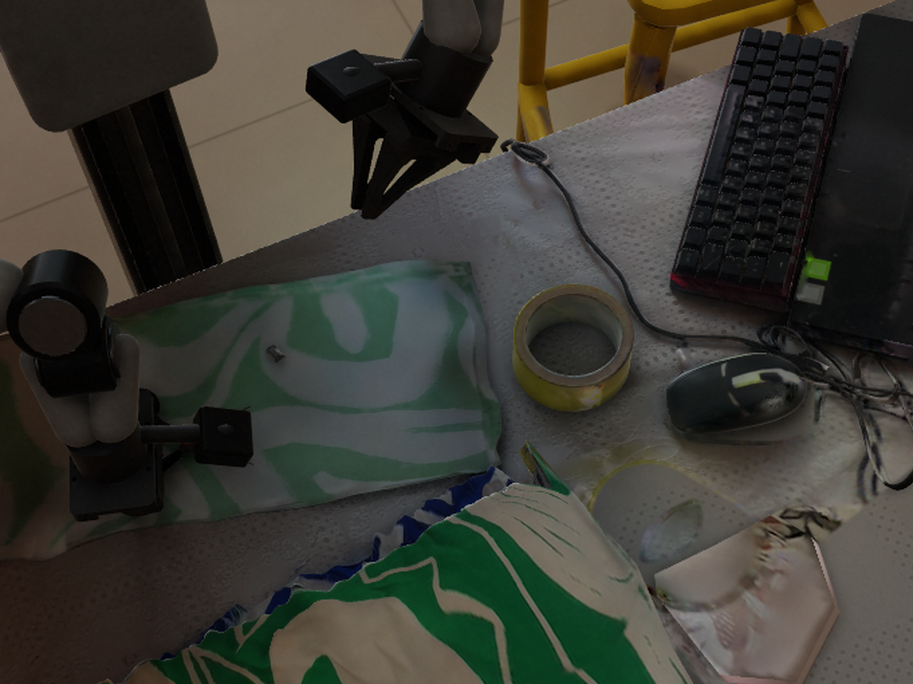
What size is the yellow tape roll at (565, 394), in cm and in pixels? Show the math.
Real size ≈ 11.0 cm
Edges: (570, 411), (576, 284)
Apparent size = sqrt((576 - 570)^2 + (411 - 284)^2) = 127 px
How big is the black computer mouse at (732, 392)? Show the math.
Real size ≈ 11.7 cm
Edges: (667, 406), (801, 379)
Apparent size = sqrt((801 - 667)^2 + (406 - 379)^2) = 137 px
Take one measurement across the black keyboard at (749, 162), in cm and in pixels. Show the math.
Real size ≈ 10.5 cm
Edges: (705, 152), (817, 179)
Apparent size = sqrt((817 - 705)^2 + (179 - 152)^2) = 115 px
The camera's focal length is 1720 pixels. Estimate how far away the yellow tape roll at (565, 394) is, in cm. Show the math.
Depth = focal length * real size / apparent size = 1720 * 11.0 / 127 = 149.0 cm
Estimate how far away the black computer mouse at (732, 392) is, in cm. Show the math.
Depth = focal length * real size / apparent size = 1720 * 11.7 / 137 = 146.9 cm
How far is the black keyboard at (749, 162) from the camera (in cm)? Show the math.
Depth = focal length * real size / apparent size = 1720 * 10.5 / 115 = 157.0 cm
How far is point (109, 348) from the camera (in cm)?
124.1
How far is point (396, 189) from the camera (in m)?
1.241
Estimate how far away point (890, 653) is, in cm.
134.1
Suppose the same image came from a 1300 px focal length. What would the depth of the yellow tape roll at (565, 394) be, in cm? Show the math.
Depth = focal length * real size / apparent size = 1300 * 11.0 / 127 = 112.6 cm
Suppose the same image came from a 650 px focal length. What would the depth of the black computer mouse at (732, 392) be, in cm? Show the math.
Depth = focal length * real size / apparent size = 650 * 11.7 / 137 = 55.5 cm
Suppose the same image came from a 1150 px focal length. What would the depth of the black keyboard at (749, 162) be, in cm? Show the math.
Depth = focal length * real size / apparent size = 1150 * 10.5 / 115 = 105.0 cm
